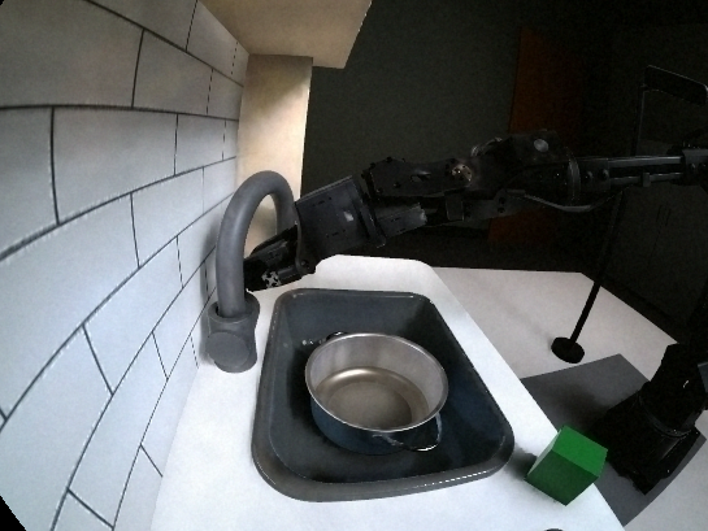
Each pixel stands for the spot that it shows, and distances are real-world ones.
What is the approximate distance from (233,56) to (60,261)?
0.221m

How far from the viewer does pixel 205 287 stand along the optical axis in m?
0.235

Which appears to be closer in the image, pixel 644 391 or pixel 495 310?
pixel 644 391

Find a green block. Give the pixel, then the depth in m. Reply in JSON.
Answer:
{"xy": [554, 464], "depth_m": 0.126}

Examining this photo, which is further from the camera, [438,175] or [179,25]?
[438,175]

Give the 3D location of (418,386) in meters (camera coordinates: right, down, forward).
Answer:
(0.064, 0.123, 0.288)

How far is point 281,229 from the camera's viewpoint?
0.953 feet

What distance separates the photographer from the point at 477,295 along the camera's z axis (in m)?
0.659

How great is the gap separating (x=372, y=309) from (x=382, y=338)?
58 millimetres

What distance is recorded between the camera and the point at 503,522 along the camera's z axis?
0.384 ft

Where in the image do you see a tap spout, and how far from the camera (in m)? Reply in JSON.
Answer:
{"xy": [244, 207], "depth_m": 0.194}

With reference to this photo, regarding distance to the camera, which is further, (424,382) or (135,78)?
(424,382)

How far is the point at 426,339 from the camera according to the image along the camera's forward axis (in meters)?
0.330

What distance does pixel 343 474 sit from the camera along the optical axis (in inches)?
8.00

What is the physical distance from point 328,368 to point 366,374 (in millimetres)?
48

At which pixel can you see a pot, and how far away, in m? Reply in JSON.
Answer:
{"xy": [348, 387], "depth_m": 0.295}

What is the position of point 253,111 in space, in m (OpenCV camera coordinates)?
(-0.103, -0.154, 0.269)

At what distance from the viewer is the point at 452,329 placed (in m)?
0.308

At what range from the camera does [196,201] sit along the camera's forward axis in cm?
19.7

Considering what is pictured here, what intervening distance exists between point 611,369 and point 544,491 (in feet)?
1.467
